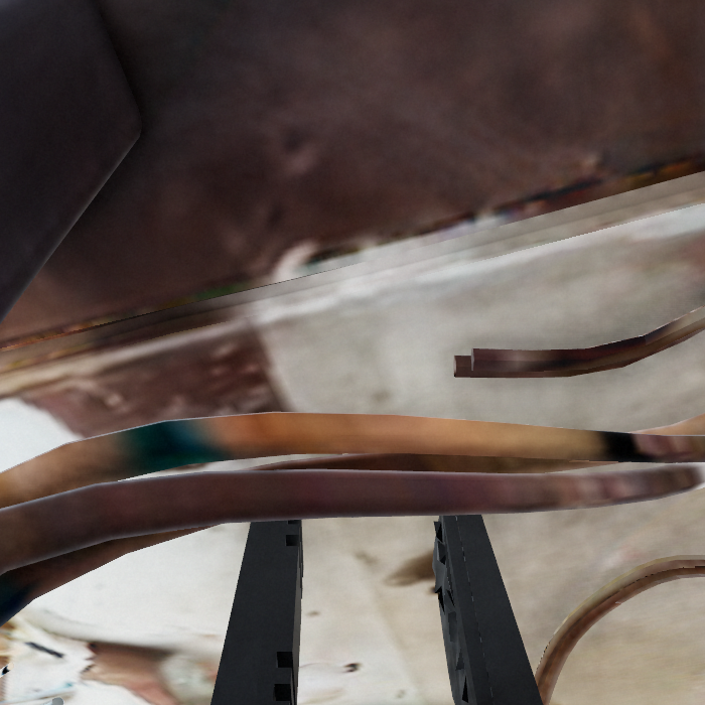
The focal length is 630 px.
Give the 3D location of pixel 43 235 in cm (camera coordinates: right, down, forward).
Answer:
(-3.0, -1.1, 6.0)

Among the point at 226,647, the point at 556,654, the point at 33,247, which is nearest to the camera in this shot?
the point at 33,247

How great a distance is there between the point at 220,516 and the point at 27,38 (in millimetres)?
51

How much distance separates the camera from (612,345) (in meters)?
0.084

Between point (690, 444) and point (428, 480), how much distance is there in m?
0.033

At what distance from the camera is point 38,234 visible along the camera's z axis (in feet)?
0.194

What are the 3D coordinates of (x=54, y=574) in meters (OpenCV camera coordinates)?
(-0.018, 0.013, 0.038)

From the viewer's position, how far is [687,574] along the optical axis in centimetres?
11.1

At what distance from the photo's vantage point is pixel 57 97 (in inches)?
2.51

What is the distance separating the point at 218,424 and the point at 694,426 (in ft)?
0.184

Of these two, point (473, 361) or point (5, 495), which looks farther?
point (473, 361)

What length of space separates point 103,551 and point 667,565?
0.344 ft

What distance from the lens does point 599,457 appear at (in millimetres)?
59

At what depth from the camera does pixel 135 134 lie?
0.079m

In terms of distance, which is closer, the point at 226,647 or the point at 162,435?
the point at 162,435

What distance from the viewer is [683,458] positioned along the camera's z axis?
6.4 cm

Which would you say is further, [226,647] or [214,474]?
[226,647]

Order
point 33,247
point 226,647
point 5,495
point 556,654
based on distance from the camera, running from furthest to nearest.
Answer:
point 556,654 → point 226,647 → point 33,247 → point 5,495

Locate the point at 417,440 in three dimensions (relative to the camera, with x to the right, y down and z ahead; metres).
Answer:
(0.005, 0.007, 0.050)

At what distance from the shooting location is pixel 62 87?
0.212 feet

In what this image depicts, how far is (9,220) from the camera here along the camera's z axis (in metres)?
0.056
